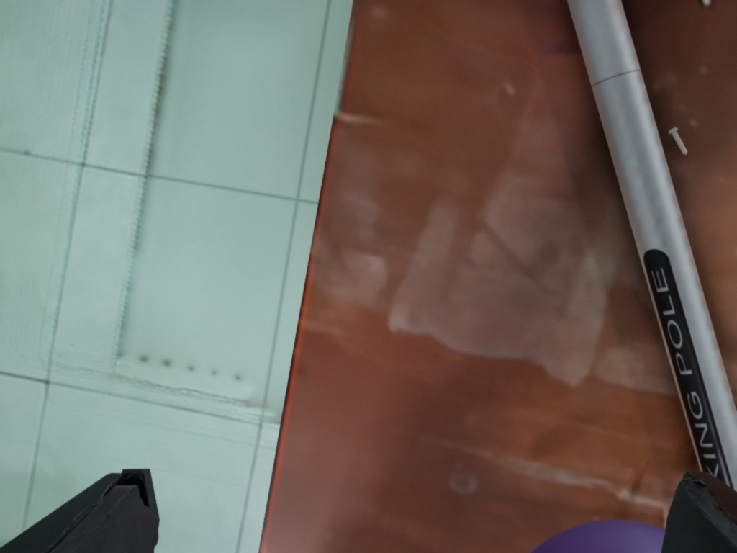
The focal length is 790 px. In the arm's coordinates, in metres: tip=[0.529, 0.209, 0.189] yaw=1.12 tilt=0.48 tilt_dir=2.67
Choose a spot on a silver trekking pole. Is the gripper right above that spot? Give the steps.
Silver trekking pole: pixel (635, 126)
Where the gripper would land: (410, 322)
Error right in the image ≈ 0.085 m
Error up in the image ≈ 0.075 m
Image right, in the arm's axes = (cos(yaw), sin(yaw)) = (cos(1.12), sin(1.12)) = (0.436, 0.900)
Image up, in the arm's axes = (-sin(yaw), cos(yaw)) = (-0.900, 0.436)
Move = error right × image right + error up × image up = 0.085 × (0.436, 0.900) + 0.075 × (-0.900, 0.436) = (-0.030, 0.109) m
Goal = tip + move = (0.529, 0.209) + (-0.030, 0.109) = (0.499, 0.318) m
Length of the move = √((-0.030)² + 0.109²) = 0.113 m
Lined up (within 0.02 m)? 0.113 ≥ 0.02, so no
